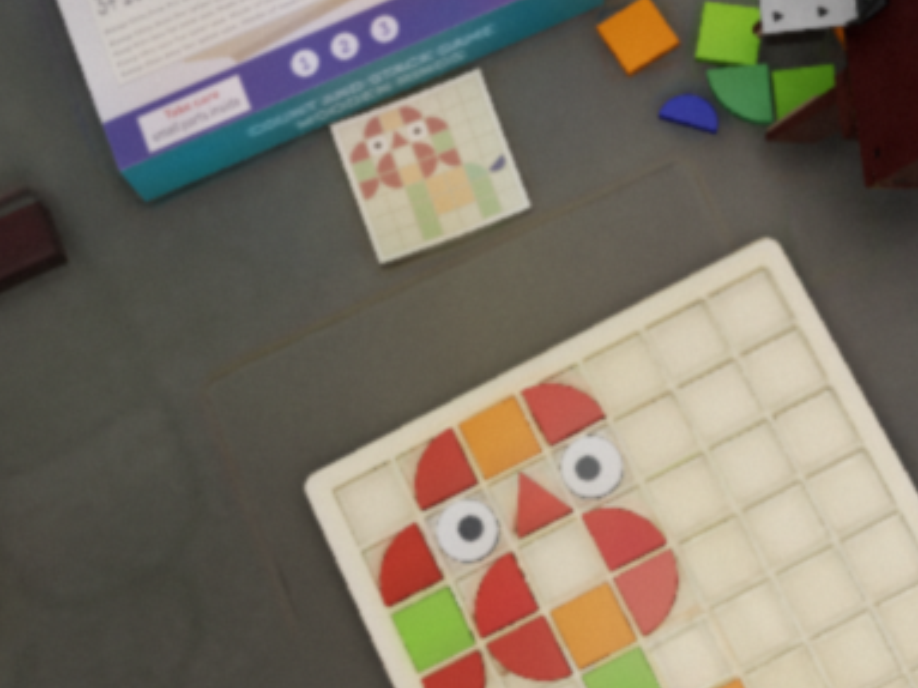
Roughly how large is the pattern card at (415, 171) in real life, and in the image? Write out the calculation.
Actual span ≈ 6.9 cm
Endpoints: (354, 194), (505, 138)
Span in the image = √((505 − 354)² + (194 − 138)²) = 161 px
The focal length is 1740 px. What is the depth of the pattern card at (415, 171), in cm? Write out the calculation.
Distance from the camera = focal length × actual span ÷ span in the image = 1740 × 6.9 ÷ 161 = 74.6 cm
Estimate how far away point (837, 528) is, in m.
0.697
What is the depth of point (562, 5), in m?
0.741
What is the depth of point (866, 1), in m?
0.612
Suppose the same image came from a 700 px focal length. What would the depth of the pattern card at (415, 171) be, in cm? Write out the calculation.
Distance from the camera = focal length × actual span ÷ span in the image = 700 × 6.9 ÷ 161 = 30.0 cm
